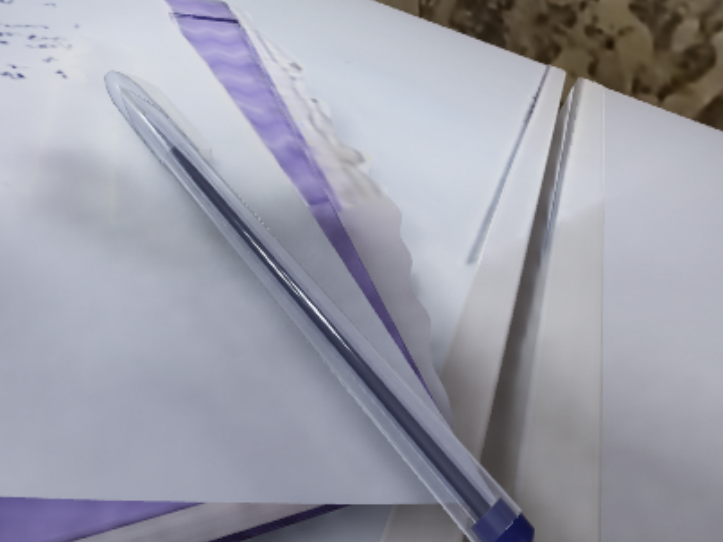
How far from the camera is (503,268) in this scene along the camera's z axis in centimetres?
16.4

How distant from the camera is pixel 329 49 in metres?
0.27

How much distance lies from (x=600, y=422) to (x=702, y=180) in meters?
0.19

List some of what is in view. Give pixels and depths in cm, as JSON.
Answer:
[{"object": "clear pen", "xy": [404, 428], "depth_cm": 7.7}]

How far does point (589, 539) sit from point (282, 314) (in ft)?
0.26

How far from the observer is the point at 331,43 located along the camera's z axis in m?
0.27

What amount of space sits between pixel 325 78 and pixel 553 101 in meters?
0.14

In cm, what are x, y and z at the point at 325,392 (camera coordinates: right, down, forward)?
(-0.6, 2.0, 8.6)

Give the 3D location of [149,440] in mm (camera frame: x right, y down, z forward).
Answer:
(-31, 24, 73)

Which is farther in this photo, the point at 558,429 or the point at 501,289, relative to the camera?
the point at 501,289

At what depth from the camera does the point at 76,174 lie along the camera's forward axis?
109 mm

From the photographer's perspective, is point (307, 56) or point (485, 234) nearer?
point (485, 234)

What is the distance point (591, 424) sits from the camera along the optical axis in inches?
5.02

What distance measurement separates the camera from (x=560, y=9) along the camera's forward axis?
37.0cm

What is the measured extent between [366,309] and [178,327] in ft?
0.12

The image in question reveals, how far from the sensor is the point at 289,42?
26.0cm

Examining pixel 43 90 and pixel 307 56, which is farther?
pixel 307 56

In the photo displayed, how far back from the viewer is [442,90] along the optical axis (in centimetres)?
26.2
